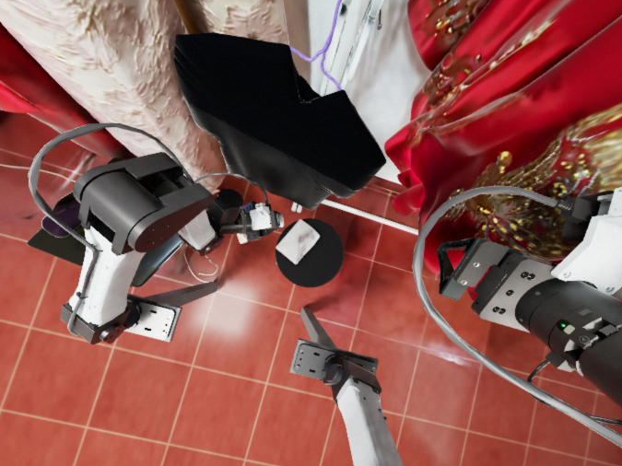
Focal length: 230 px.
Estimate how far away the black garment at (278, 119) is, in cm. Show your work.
True size ≈ 37.7 cm
Endpoints: (219, 33), (330, 194)
Size in pixels = sqrt((330 - 219)^2 + (194 - 33)^2) = 196 px
Distance from the camera = focal length * true size / size in pixels = 230 * 37.7 / 196 = 44.2 cm
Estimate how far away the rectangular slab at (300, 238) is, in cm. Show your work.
True size ≈ 13.8 cm
Endpoints: (285, 256), (311, 226)
Size in pixels = sqrt((311 - 285)^2 + (256 - 226)^2) = 40 px
Distance from the camera = focal length * true size / size in pixels = 230 * 13.8 / 40 = 79.3 cm
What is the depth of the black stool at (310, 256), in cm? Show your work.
True size ≈ 24.6 cm
Endpoints: (289, 280), (335, 230)
Size in pixels = sqrt((335 - 289)^2 + (280 - 230)^2) = 68 px
Distance from the camera = focal length * true size / size in pixels = 230 * 24.6 / 68 = 83.2 cm
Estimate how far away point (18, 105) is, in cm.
37.7
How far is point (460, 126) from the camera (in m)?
0.336
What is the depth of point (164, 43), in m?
0.353
